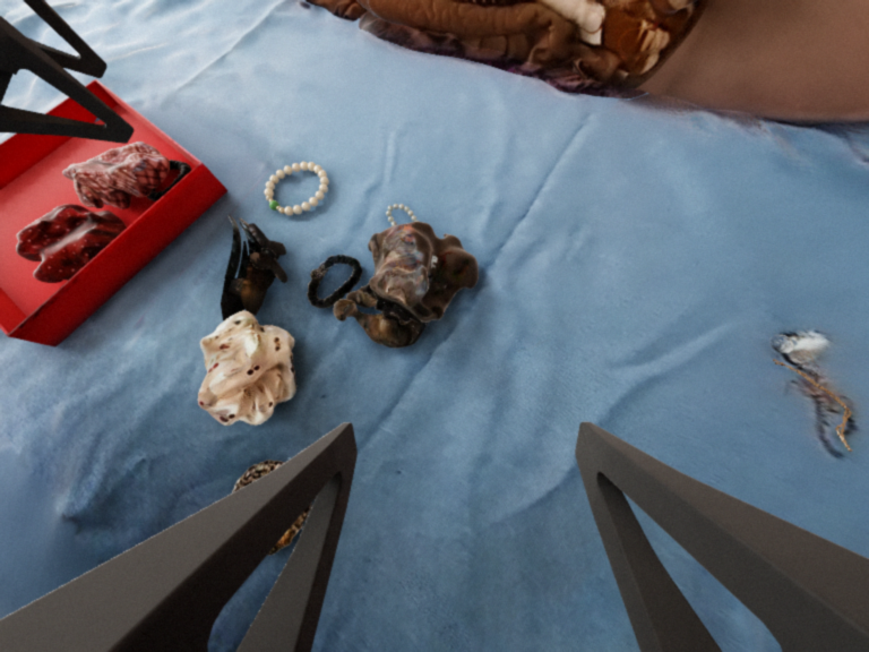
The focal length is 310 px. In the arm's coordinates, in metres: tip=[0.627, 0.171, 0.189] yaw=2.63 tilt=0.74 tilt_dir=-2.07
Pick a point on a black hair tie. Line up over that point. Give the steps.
Black hair tie: pixel (324, 268)
Where the gripper would land: (460, 435)
Offset right in the picture ≈ -0.129 m
Offset up in the picture ≈ 0.155 m
Picture right, in the arm's axes = (cos(yaw), sin(yaw)) = (cos(2.63), sin(2.63)) = (-0.872, 0.490)
Picture up, in the arm's axes = (-sin(yaw), cos(yaw)) = (-0.490, -0.872)
Move = offset right · picture right + offset up · picture up = -0.129 · (-0.872, 0.490) + 0.155 · (-0.490, -0.872) = (0.037, -0.198) m
New position = tip + move = (0.627, 0.171) + (0.037, -0.198) = (0.664, -0.027) m
Distance to move = √(0.037² + (-0.198)²) = 0.201 m
Lined up before moving (within 0.02 m)? 0.201 ≥ 0.02, so no
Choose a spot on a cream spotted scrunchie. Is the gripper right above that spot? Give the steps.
Cream spotted scrunchie: pixel (239, 358)
Where the gripper would land: (460, 435)
Offset right in the picture ≈ -0.158 m
Offset up in the picture ≈ 0.052 m
Picture right, in the arm's axes = (cos(yaw), sin(yaw)) = (cos(2.63), sin(2.63)) = (-0.872, 0.490)
Picture up, in the arm's axes = (-sin(yaw), cos(yaw)) = (-0.490, -0.872)
Move = offset right · picture right + offset up · picture up = -0.158 · (-0.872, 0.490) + 0.052 · (-0.490, -0.872) = (0.112, -0.123) m
New position = tip + move = (0.627, 0.171) + (0.112, -0.123) = (0.739, 0.048) m
Distance to move = √(0.112² + (-0.123)²) = 0.166 m
Lined up (within 0.02 m)? 0.166 ≥ 0.02, so no
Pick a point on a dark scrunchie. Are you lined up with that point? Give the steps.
Dark scrunchie: pixel (416, 275)
Where the gripper would land: (460, 435)
Offset right in the picture ≈ -0.028 m
Offset up in the picture ≈ 0.107 m
Picture right, in the arm's axes = (cos(yaw), sin(yaw)) = (cos(2.63), sin(2.63)) = (-0.872, 0.490)
Picture up, in the arm's axes = (-sin(yaw), cos(yaw)) = (-0.490, -0.872)
Move = offset right · picture right + offset up · picture up = -0.028 · (-0.872, 0.490) + 0.107 · (-0.490, -0.872) = (-0.028, -0.107) m
New position = tip + move = (0.627, 0.171) + (-0.028, -0.107) = (0.599, 0.064) m
Distance to move = √((-0.028)² + (-0.107)²) = 0.111 m
Lined up (within 0.02 m)? 0.111 ≥ 0.02, so no
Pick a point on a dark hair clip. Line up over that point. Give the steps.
Dark hair clip: pixel (252, 276)
Where the gripper would land: (460, 435)
Offset right in the picture ≈ -0.186 m
Offset up in the picture ≈ 0.137 m
Picture right, in the arm's axes = (cos(yaw), sin(yaw)) = (cos(2.63), sin(2.63)) = (-0.872, 0.490)
Picture up, in the arm's axes = (-sin(yaw), cos(yaw)) = (-0.490, -0.872)
Move = offset right · picture right + offset up · picture up = -0.186 · (-0.872, 0.490) + 0.137 · (-0.490, -0.872) = (0.095, -0.211) m
New position = tip + move = (0.627, 0.171) + (0.095, -0.211) = (0.722, -0.040) m
Distance to move = √(0.095² + (-0.211)²) = 0.231 m
Lined up before moving (within 0.02 m)? 0.231 ≥ 0.02, so no
